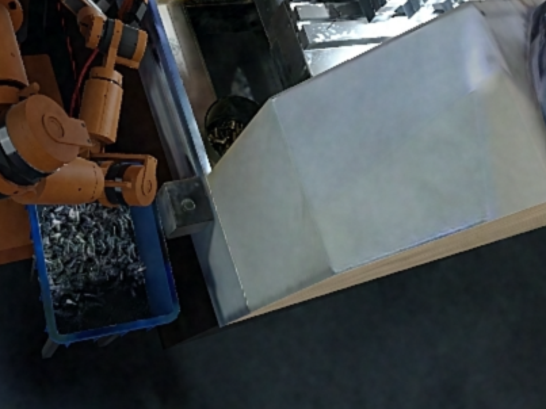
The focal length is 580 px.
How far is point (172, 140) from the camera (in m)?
1.41
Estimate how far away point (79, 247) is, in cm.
132.7
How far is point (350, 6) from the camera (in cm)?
135.6
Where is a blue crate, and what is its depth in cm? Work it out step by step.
Pixel: (98, 291)
Edges: (38, 276), (167, 254)
Size in pixels = √((167 − 38)² + (276 − 254)²) = 131 px
Physical size ≈ 26.8 cm
Distance from the camera = focal length × physical size / size in pixels = 580 × 26.8 / 131 = 118.7 cm
